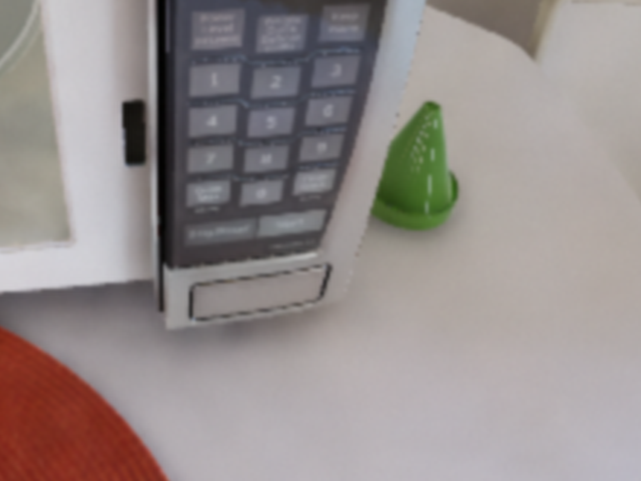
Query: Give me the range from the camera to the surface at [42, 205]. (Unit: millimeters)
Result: Somewhere near 294 millimeters.
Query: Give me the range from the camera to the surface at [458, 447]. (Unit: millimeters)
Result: Somewhere near 311 millimeters.
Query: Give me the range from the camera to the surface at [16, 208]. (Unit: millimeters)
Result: Somewhere near 289 millimeters.
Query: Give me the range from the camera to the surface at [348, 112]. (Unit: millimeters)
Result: Somewhere near 232 millimeters.
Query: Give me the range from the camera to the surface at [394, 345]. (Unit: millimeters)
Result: Somewhere near 346 millimeters.
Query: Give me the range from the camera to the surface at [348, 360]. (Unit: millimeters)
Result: Somewhere near 335 millimeters.
